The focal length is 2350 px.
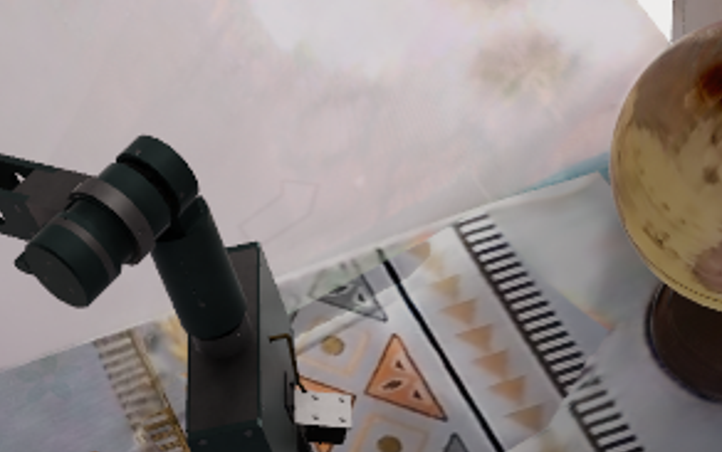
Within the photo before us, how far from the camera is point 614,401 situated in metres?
1.64

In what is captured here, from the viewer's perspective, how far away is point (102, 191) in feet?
4.05

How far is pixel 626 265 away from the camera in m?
1.73

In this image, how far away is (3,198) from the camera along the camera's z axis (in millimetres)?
1286

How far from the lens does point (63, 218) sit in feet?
4.04

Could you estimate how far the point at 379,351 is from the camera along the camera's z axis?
1.68 metres

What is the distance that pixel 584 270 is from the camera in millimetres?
1724

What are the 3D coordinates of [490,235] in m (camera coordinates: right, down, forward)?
(0.097, 0.007, 1.754)

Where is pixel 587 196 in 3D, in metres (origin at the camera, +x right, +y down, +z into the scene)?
(0.169, -0.022, 1.760)

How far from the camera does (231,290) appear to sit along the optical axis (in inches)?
51.91

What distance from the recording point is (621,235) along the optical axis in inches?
68.53

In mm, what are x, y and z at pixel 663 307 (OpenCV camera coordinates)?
(216, 58, 1676)

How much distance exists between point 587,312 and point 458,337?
9.5 centimetres
